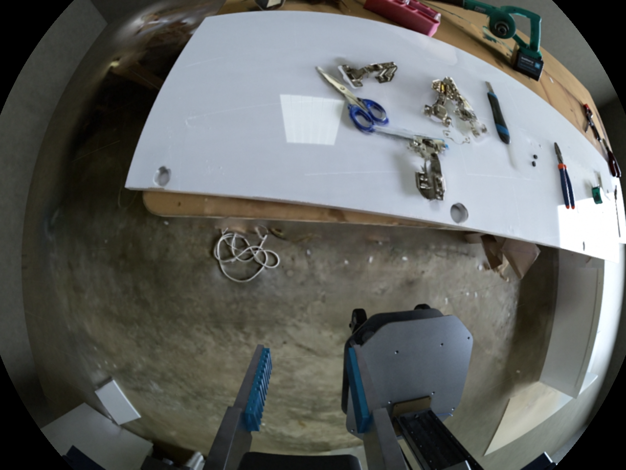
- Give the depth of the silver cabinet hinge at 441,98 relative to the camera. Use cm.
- Roughly 35.4 cm.
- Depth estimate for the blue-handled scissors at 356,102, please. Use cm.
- Approximately 35.4 cm.
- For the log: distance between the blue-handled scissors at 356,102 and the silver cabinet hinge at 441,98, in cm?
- 18.3 cm
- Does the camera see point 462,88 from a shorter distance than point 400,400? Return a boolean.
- true
